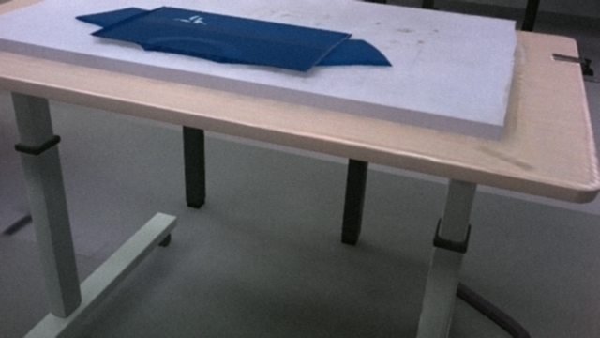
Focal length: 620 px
(1) Is the spot at [340, 107] nearer than 1 foot to the camera or not? Answer yes or no.
Solution: no
(2) How far is the spot at [352, 231] from where the picture was taken? Roughly is fine.
Solution: 5 feet
(3) Pick the farther one: the spot at [67, 155] or the spot at [17, 222].
Solution: the spot at [67, 155]
(4) Compared with the spot at [423, 279], is the spot at [310, 19] closer to the camera? Answer yes or no.
Solution: yes
(5) For this image, is the spot at [504, 26] less than 5 feet away from the camera? Answer yes or no.
Solution: yes
(6) Kindly provide the distance between the spot at [352, 231] and the spot at [310, 19]. Roughly is fine.
Solution: 2 feet
(7) Kindly provide the distance between the spot at [504, 26] and the spot at [67, 155]. Roughly is fine.
Solution: 5 feet
(8) If you measured straight from the spot at [340, 107] to the spot at [423, 279] with a ruler, what would you get? Roughly is fine.
Solution: 3 feet
